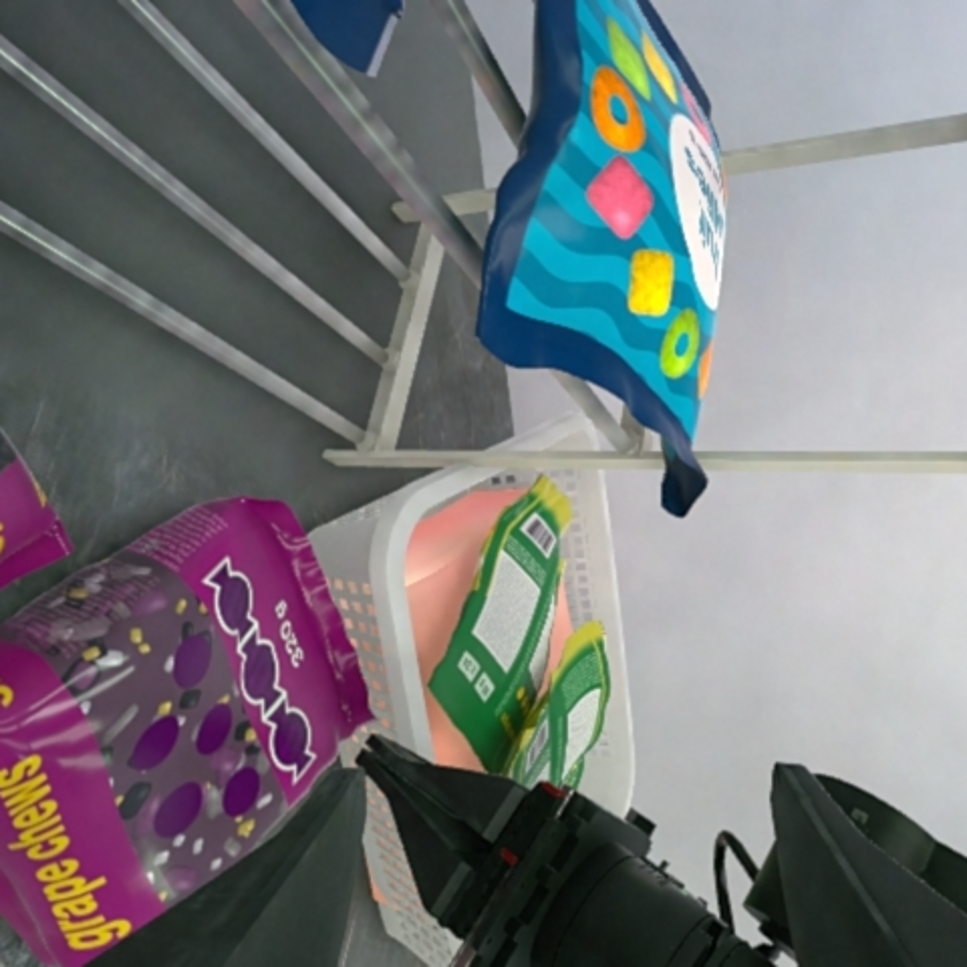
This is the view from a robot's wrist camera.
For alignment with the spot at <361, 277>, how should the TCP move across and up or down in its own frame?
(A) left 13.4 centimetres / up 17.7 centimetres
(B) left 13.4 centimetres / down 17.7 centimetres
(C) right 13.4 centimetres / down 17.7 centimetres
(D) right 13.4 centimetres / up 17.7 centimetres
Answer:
(A) left 13.4 centimetres / up 17.7 centimetres
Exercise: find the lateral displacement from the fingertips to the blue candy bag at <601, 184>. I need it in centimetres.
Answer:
right 0.9 centimetres
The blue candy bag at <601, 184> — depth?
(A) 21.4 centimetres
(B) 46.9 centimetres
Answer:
(A) 21.4 centimetres
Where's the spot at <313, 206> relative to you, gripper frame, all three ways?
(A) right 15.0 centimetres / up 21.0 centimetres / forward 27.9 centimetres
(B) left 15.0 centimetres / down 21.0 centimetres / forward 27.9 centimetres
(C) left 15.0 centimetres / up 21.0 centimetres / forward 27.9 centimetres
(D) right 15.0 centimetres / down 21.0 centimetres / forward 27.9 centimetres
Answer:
(C) left 15.0 centimetres / up 21.0 centimetres / forward 27.9 centimetres
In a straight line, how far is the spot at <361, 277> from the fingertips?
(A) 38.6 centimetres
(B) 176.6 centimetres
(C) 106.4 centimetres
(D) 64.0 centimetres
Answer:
(A) 38.6 centimetres
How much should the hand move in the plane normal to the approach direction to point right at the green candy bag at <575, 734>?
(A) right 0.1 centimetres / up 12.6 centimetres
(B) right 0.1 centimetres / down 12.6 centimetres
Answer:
(B) right 0.1 centimetres / down 12.6 centimetres
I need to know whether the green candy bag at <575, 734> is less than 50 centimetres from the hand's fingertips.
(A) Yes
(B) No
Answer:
(A) Yes
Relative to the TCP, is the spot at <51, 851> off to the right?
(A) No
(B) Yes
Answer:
(A) No
